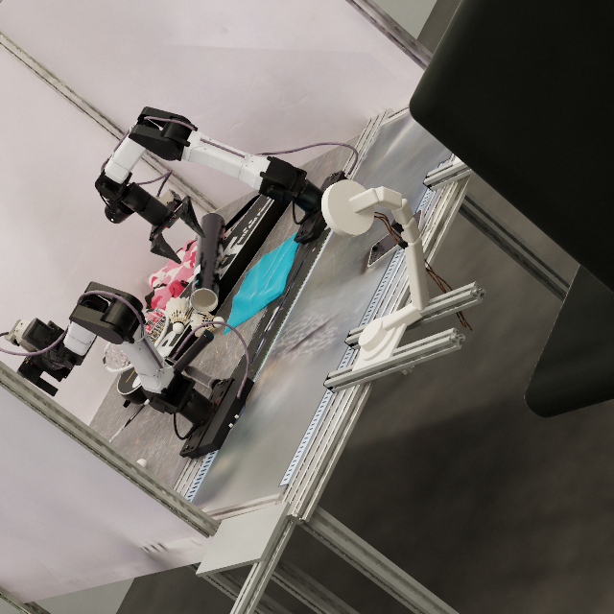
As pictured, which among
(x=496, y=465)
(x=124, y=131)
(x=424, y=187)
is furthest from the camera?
(x=124, y=131)

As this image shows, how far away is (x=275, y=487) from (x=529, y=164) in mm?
937

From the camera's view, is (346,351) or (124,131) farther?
(124,131)

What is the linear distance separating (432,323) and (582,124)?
243.0 centimetres

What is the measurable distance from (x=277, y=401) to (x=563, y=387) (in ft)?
2.18

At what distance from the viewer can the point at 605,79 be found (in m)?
3.45

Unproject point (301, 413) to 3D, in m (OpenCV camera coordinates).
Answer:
(-0.011, 0.212, 4.033)

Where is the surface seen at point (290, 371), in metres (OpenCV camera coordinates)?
(-0.035, 0.135, 4.222)

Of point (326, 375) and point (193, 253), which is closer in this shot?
point (326, 375)

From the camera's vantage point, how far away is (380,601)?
16.343 feet

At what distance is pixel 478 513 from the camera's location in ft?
15.99

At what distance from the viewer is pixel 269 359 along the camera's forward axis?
4364 millimetres

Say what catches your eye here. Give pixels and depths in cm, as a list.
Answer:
- teal cloth (261,279): 470.8 cm
- black shuttlecock tube (213,249): 486.8 cm
- phone (378,251): 423.6 cm
- white shuttlecock (178,327): 478.3 cm

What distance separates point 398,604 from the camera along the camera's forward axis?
16.066 feet

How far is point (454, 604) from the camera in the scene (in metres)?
4.69

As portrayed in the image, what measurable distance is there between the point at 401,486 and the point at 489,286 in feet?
2.27

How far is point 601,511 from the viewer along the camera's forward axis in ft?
14.59

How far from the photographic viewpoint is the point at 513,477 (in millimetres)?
4852
